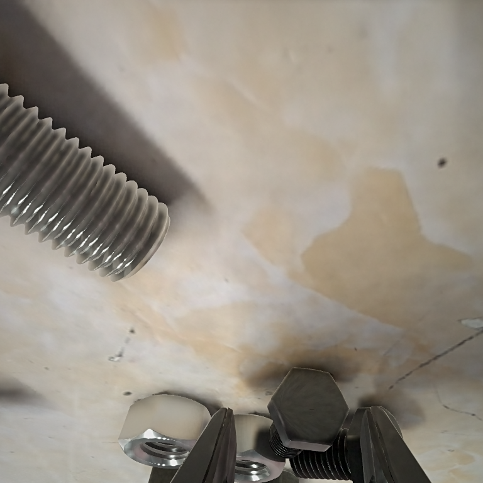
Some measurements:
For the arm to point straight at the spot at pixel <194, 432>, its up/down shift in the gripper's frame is 1.0 cm down.
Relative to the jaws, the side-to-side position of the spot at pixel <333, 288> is 0.7 cm to the right.
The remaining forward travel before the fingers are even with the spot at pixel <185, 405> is 1.3 cm.
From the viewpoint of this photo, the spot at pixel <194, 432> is 10.4 cm away.
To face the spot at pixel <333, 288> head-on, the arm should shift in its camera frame up.
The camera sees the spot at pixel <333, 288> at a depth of 7.9 cm.
